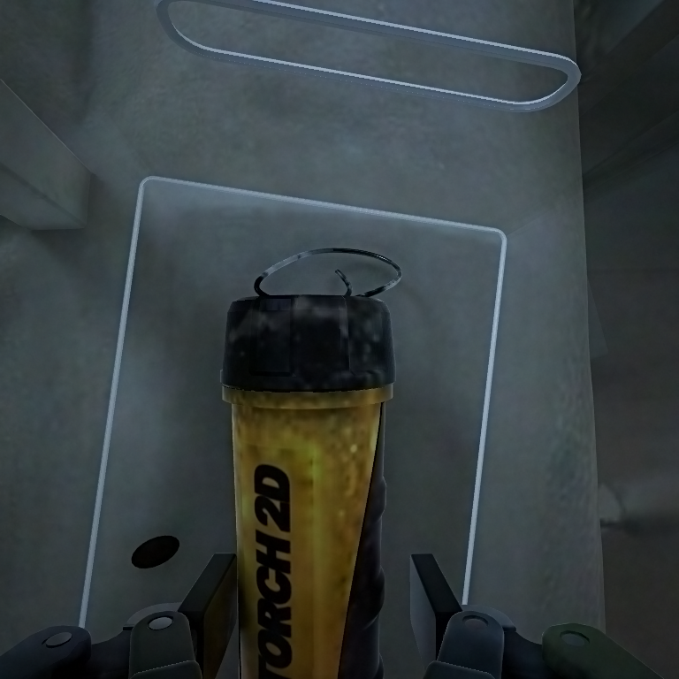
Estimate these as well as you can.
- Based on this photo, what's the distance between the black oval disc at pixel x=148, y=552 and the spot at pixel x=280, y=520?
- roughly 0.076 m
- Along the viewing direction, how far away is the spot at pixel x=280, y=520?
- roughly 0.123 m
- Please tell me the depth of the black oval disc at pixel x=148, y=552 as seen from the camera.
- roughly 0.169 m
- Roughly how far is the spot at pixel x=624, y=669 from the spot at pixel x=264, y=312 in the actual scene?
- roughly 0.105 m
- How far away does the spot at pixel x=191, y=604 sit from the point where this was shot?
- roughly 0.115 m
